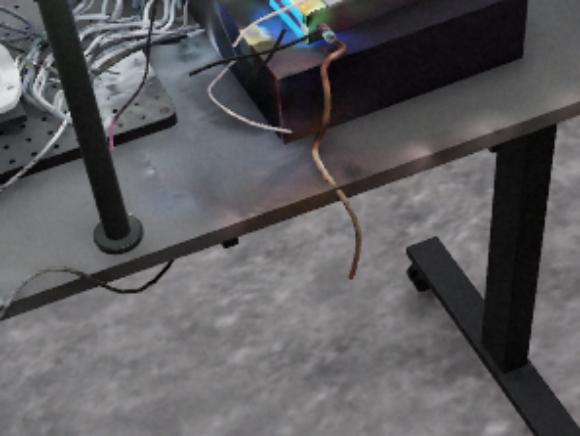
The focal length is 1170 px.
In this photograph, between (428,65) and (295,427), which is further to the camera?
(295,427)

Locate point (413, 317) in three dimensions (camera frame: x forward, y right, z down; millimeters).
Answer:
(2344, 241, 195)

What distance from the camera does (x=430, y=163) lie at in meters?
1.250

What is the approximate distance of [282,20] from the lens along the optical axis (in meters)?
1.266

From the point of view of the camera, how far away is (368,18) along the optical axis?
4.087 feet

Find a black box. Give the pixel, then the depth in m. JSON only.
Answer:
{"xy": [438, 43], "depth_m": 1.265}

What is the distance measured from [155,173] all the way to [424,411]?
1.094 meters

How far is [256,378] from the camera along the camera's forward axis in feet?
7.399

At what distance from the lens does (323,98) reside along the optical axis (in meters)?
1.243

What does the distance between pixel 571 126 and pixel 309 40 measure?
1620mm

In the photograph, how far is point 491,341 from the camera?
2133mm

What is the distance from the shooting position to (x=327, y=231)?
2.520m

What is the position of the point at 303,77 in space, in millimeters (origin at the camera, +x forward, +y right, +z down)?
(1210, 14, -146)

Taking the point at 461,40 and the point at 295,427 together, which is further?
the point at 295,427

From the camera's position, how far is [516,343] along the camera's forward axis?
208.2cm

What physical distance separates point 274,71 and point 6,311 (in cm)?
36.4

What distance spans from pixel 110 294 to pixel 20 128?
116.6 centimetres
